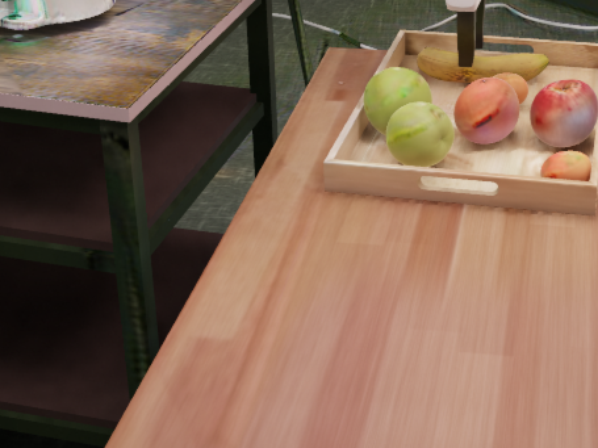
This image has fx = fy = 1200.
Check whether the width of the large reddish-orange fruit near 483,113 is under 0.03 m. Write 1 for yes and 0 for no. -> 0
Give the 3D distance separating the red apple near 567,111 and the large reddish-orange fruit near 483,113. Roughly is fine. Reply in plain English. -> The distance is about 0.1 m.
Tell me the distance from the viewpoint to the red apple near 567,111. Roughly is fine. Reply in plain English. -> It's 1.3 m away.
